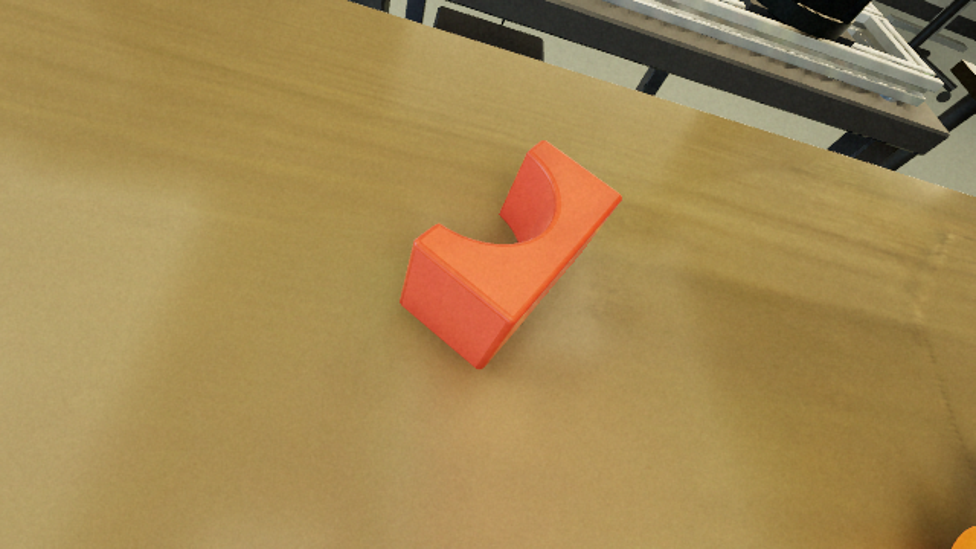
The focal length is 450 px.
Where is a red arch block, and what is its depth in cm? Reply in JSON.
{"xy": [485, 288], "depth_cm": 10.1}
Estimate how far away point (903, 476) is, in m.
0.143
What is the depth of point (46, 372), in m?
0.095
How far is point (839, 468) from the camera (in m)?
0.137
